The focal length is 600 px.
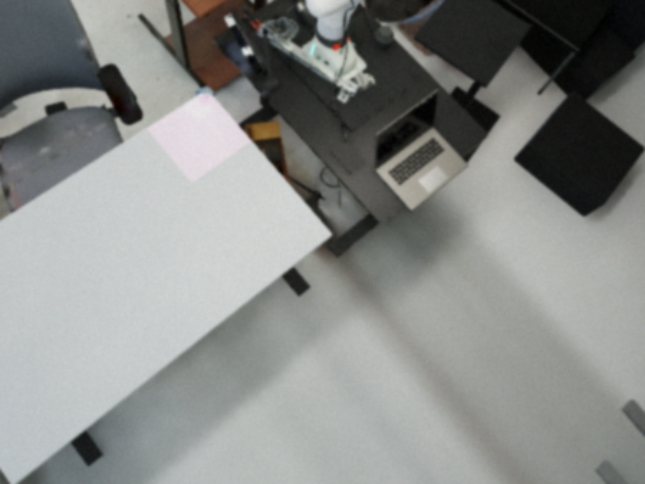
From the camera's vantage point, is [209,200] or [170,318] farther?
[209,200]

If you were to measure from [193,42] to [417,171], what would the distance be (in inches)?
60.16

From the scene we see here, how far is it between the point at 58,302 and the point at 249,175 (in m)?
0.73

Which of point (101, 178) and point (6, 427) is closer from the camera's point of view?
point (6, 427)

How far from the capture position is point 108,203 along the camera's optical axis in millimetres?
1995

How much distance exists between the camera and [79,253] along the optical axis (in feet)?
6.35

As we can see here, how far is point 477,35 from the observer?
2579 millimetres

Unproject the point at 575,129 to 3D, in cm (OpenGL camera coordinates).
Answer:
(129.1, 57.2, -301.5)

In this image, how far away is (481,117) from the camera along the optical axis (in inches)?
125.43

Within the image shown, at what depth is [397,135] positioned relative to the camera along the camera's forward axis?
85.52 inches

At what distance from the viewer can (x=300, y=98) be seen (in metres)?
2.32

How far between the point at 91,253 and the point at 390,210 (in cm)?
104.3

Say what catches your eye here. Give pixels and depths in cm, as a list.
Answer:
- laptop [414,180]: 225.3 cm
- grey chair [50,49]: 215.5 cm

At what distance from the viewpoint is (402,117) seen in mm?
2105

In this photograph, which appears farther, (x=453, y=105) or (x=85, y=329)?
(x=453, y=105)

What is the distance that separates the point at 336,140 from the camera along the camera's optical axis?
2.29m

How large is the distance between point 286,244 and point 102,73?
909 millimetres

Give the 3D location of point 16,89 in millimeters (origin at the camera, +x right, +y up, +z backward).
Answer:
(-1154, 575, -2277)
